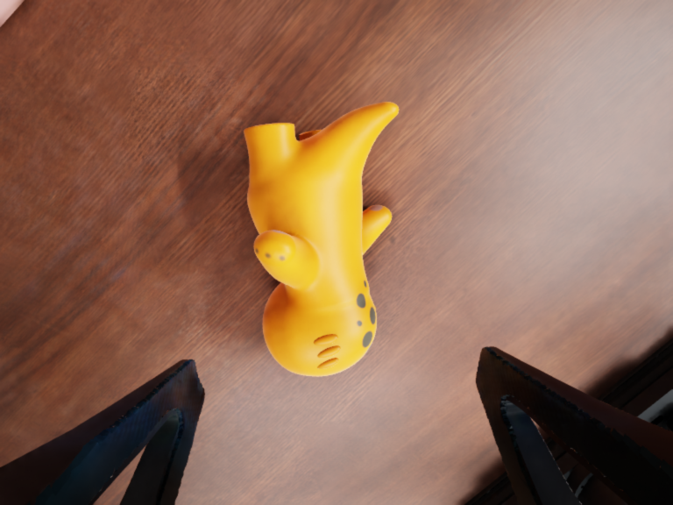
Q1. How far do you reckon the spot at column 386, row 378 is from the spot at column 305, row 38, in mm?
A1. approx. 229 millimeters

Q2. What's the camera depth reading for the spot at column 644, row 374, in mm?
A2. approx. 245 millimeters

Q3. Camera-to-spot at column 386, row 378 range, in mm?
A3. approx. 233 millimeters

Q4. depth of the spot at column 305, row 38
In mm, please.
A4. approx. 178 millimeters

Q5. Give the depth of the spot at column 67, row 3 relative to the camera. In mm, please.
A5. approx. 166 millimeters

